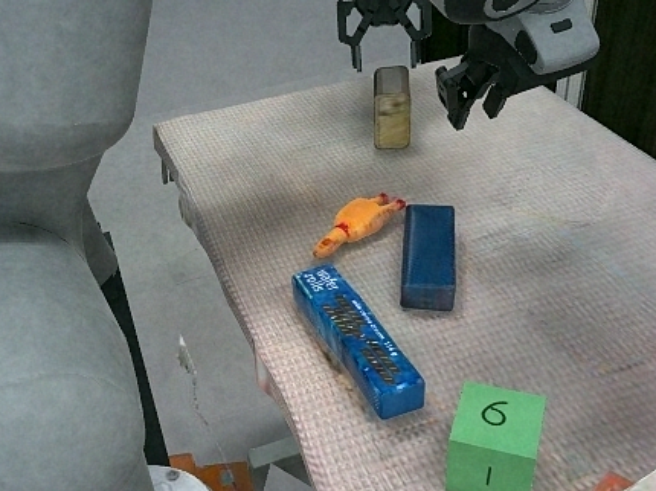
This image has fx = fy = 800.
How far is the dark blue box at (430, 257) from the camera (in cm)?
89.2
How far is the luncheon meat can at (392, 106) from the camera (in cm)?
118.6
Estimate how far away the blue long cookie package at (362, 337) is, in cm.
82.9
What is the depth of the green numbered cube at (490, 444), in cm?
61.8
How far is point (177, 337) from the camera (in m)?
1.963
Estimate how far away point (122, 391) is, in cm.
33.0
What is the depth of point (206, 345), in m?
1.932
